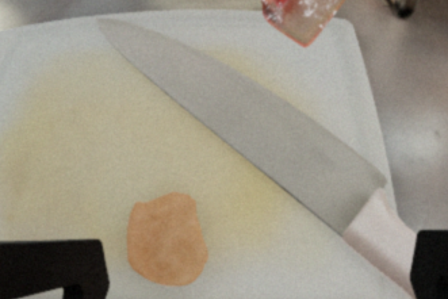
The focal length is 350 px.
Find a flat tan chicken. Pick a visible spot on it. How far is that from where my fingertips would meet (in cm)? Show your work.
Where the fingertips would meet: pixel (257, 264), depth ≈ 8.4 cm
Flat tan chicken: pixel (171, 237), depth ≈ 16.7 cm
Ahead = object depth − fingertip depth = 16.7 − 8.4 = 8.3 cm
Right of the fingertips ≈ -4.4 cm
Down from the fingertips ≈ 0.4 cm
Distance = √(ahead² + right² + down²) = √(8.3² + (-4.4)² + 0.4²) = 9.4 cm
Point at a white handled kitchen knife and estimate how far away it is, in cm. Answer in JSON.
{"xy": [372, 233], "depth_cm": 17.8}
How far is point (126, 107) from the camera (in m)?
0.211
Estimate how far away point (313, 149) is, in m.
0.205
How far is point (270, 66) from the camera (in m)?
0.235
